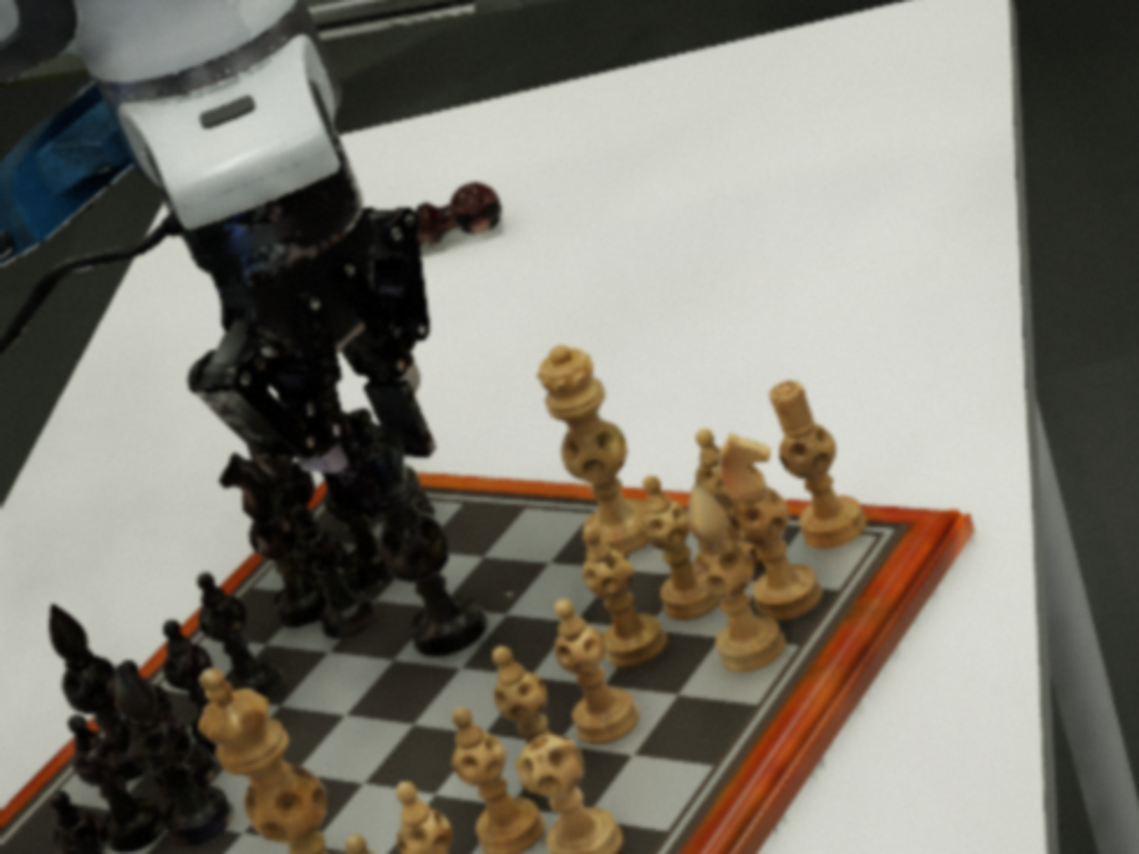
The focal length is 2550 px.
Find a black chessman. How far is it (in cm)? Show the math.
Pixel: (269, 514)
Edges: (237, 453), (310, 625)
Span in pixels = √((310 - 237)² + (625 - 453)²) = 187 px
True span ≈ 9.1 cm
Distance from the camera = focal length × true span / span in pixels = 2550 × 9.1 / 187 = 124.1 cm
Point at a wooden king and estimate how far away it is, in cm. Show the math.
Pixel: (269, 801)
Edges: (245, 810), (314, 776)
Span in pixels = √((314 - 245)² + (810 - 776)²) = 77 px
True span ≈ 3.0 cm
Distance from the camera = focal length × true span / span in pixels = 2550 × 3.0 / 77 = 99.4 cm
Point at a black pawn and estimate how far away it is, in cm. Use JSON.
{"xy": [229, 614], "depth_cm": 114.3}
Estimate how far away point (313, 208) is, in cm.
101.6
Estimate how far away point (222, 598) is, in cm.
114.3
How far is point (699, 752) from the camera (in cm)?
104.6
